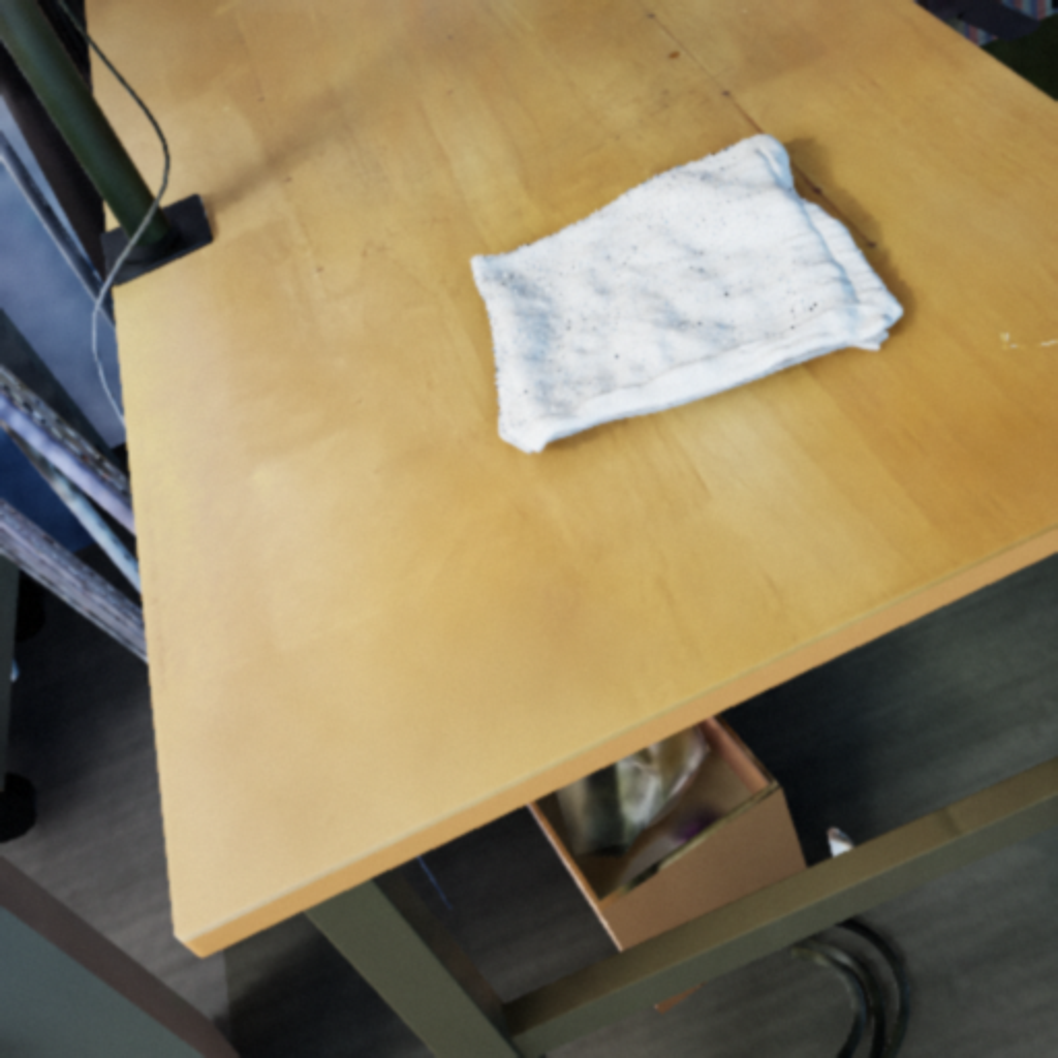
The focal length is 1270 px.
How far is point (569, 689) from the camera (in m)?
0.576
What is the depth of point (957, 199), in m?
0.717
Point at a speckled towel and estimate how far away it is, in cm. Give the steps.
Pixel: (691, 246)
Edges: (492, 340), (849, 232)
Size in the image = sqrt((849 - 492)**2 + (340 - 232)**2) = 373 px
True size ~ 20.8 cm
Distance = focal length * true size / size in the image = 1270 * 20.8 / 373 = 70.8 cm
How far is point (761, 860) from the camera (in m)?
1.259
